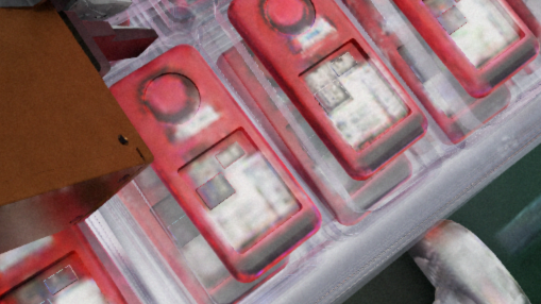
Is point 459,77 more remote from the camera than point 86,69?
yep

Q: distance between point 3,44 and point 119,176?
5.4cm

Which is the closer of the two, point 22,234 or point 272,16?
point 22,234

